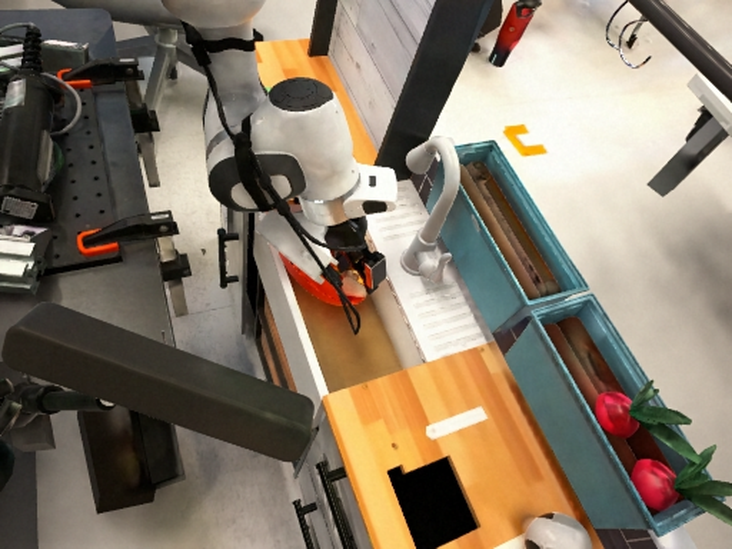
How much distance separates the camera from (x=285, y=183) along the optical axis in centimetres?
60.6

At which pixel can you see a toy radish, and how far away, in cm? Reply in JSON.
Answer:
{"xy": [646, 479], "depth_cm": 56.0}

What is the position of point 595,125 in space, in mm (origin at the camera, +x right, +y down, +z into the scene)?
(925, -602, 2115)

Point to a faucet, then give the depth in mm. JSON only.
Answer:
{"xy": [426, 153], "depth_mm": 732}

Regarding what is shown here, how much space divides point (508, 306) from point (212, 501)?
2.660 feet

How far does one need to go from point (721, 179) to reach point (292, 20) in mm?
1818

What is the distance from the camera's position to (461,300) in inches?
32.53

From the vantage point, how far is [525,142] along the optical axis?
77.43 inches

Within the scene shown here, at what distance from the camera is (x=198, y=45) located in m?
0.576

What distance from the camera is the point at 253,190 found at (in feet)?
1.950

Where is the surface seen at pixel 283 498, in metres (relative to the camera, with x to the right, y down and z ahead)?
(-0.182, 0.494, 1.159)

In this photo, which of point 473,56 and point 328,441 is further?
point 473,56

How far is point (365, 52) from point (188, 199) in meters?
0.810

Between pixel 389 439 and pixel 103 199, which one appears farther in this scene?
pixel 389 439

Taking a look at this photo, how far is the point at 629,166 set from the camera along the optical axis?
2023 millimetres

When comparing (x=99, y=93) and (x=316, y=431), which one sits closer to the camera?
(x=99, y=93)

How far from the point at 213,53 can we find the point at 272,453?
18.59 inches

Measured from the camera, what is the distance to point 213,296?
4.510ft

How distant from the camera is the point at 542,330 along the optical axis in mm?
622
